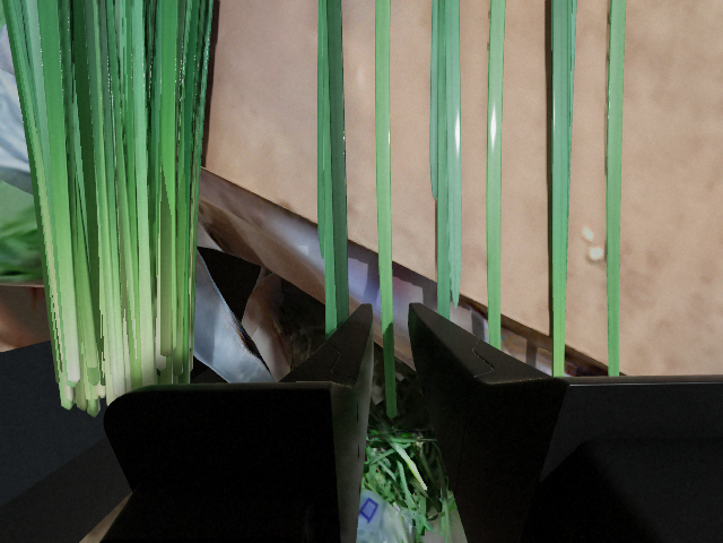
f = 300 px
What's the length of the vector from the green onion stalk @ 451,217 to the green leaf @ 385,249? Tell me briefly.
About 1.1 in apart.
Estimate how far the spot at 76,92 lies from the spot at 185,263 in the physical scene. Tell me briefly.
Roughly 2.4 in.
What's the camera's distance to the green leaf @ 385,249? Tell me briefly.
Roughly 4.6 in from the viewpoint.
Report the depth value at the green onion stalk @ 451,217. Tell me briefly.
Roughly 4.5 in from the viewpoint.
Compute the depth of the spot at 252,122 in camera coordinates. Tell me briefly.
I'd estimate 4.6 in.
